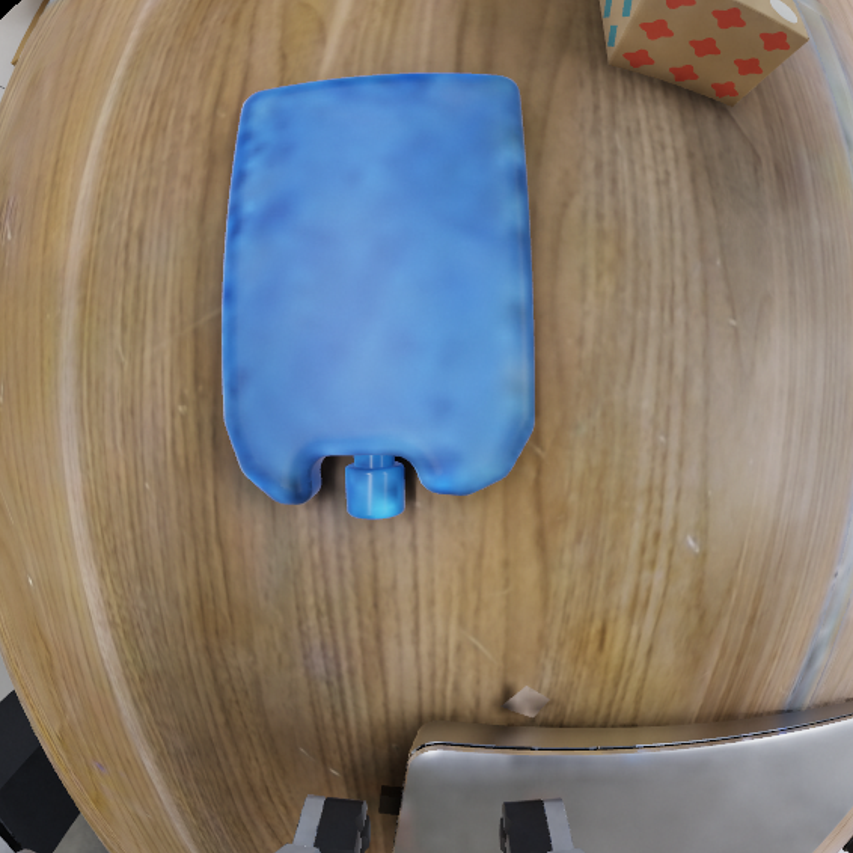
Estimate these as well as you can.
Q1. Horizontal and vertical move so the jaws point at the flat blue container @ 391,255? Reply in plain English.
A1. 1.2 cm to the left and 13.6 cm up, roughly.

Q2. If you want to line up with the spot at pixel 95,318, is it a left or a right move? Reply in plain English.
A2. Left for the spot at pixel 95,318.

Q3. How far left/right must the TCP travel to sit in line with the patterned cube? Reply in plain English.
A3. Looks like 7.1 cm to the right.

